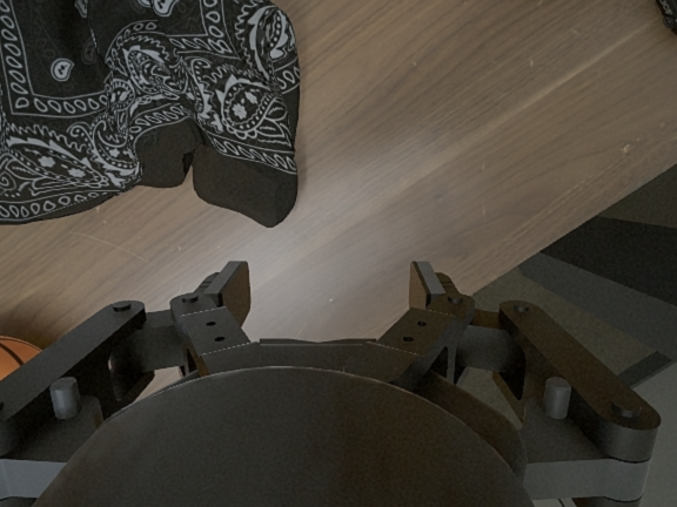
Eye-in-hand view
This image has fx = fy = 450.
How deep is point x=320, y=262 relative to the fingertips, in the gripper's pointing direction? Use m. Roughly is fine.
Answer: Estimated 0.19 m.
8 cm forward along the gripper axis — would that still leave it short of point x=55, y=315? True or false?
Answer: true
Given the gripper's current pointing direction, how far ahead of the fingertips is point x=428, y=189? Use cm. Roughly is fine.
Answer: Around 20 cm forward.
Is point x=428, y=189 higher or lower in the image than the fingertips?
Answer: Point x=428, y=189 is higher in the image.
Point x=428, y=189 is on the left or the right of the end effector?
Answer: Right, as far as I can tell.
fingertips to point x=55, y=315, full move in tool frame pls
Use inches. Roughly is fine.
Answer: Move 10 in left, 4 in down and 7 in forward.
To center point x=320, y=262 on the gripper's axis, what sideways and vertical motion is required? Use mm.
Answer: In the gripper's own frame, pointing the fingers straight at point x=320, y=262 calls for a shift of 17 mm left and 57 mm down.
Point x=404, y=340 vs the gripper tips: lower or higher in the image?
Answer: In the image, point x=404, y=340 appears lower than the gripper tips.
